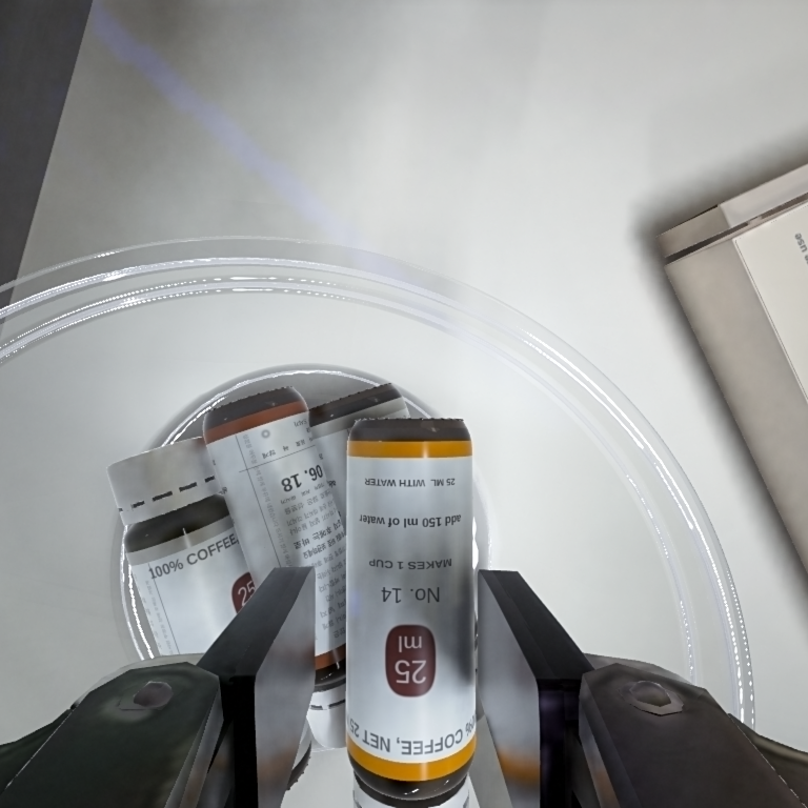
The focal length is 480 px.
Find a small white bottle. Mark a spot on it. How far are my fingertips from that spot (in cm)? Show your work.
Where the fingertips would meet: at (396, 624), depth ≈ 8.6 cm
Small white bottle: at (387, 463), depth ≈ 8.1 cm
Forward = object depth − fingertip depth = 8.1 − 8.6 = -0.5 cm
Right of the fingertips ≈ -0.1 cm
Down from the fingertips ≈ -3.0 cm
Total distance = √(forward² + right² + down²) = √((-0.5)² + (-0.1)² + (-3.0)²) = 3.0 cm
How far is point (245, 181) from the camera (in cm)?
12.8
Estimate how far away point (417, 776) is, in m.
0.078
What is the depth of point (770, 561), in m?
0.143
